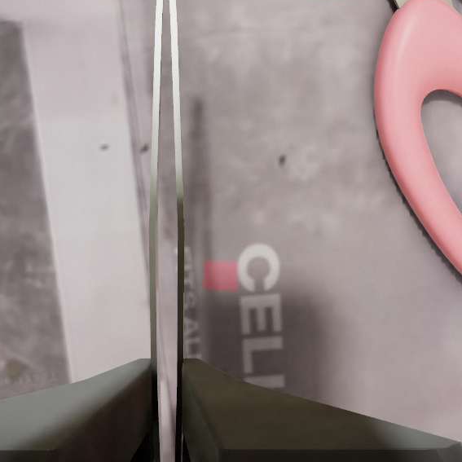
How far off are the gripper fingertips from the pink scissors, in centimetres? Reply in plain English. Distance from the fingertips to the pink scissors: 8.8 centimeters.
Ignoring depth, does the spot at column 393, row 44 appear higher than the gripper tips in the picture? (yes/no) Yes.
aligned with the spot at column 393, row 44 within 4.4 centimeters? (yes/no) No.
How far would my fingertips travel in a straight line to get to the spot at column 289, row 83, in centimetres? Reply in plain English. The spot at column 289, row 83 is located 7.9 centimeters from the end effector's fingertips.
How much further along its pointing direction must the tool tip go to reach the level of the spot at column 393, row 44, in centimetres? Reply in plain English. The forward offset of the spot at column 393, row 44 from the gripper's fingertips along the gripper's pointing direction is 5.0 centimeters.
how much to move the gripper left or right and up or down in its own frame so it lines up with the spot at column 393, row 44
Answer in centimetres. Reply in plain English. To line the gripper up with the spot at column 393, row 44 in its own frame, it should move 4.8 centimeters right and 5.7 centimeters up.
